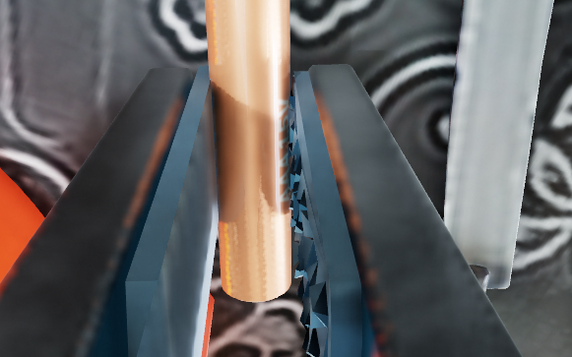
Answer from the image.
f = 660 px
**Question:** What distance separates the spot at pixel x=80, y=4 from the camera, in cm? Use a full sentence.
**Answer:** The spot at pixel x=80, y=4 has a depth from the camera of 11.3 cm.

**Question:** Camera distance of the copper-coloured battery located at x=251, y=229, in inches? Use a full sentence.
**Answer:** Seen from the camera, the copper-coloured battery located at x=251, y=229 lies at a depth of 3.4 in.

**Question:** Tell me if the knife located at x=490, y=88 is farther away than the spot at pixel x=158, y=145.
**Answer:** yep

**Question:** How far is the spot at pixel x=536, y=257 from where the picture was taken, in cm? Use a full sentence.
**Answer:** The distance from the camera to the spot at pixel x=536, y=257 is 13.7 cm.

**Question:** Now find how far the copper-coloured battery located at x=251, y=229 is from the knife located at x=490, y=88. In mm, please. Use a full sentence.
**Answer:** In the real scene, the knife located at x=490, y=88 and the copper-coloured battery located at x=251, y=229 are separated by 55 mm, point to point.

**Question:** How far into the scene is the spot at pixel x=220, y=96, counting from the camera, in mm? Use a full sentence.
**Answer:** From where the picture was taken, the spot at pixel x=220, y=96 is about 80 mm away.

